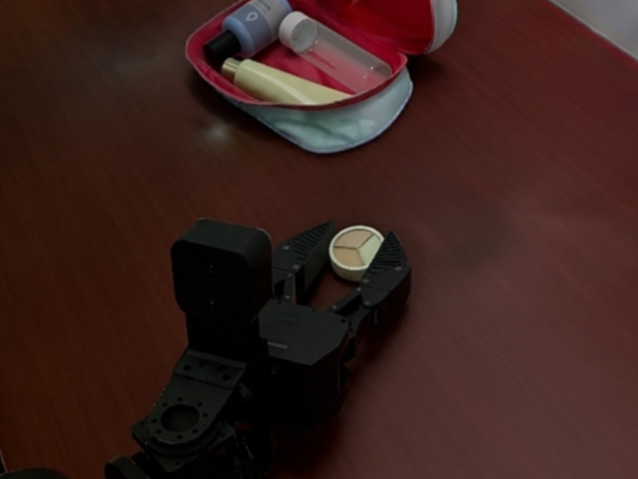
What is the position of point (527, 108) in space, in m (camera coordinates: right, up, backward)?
(0.184, 0.116, -0.738)

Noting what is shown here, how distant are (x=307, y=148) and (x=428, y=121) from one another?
11.1 centimetres

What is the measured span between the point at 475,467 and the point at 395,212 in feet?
0.750

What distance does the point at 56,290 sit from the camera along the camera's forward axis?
27.09 inches

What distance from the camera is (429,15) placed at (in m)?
0.763

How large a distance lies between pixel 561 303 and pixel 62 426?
38.0 cm

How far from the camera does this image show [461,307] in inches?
24.30

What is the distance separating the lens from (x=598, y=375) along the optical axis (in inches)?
22.33

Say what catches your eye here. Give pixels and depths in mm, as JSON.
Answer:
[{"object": "clear bottle", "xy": [346, 57], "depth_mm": 759}, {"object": "blue bottle", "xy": [269, 8], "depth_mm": 816}]

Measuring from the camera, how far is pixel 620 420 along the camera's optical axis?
545 mm

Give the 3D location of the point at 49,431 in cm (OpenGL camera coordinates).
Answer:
(-20.2, -14.4, -60.2)

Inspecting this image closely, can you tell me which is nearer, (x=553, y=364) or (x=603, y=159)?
(x=553, y=364)

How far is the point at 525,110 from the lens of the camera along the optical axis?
0.737 metres

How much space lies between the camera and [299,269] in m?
0.600

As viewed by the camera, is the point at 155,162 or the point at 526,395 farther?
the point at 155,162

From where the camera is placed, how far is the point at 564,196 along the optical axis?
2.196ft

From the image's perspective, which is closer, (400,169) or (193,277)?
(193,277)

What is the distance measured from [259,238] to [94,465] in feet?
0.827
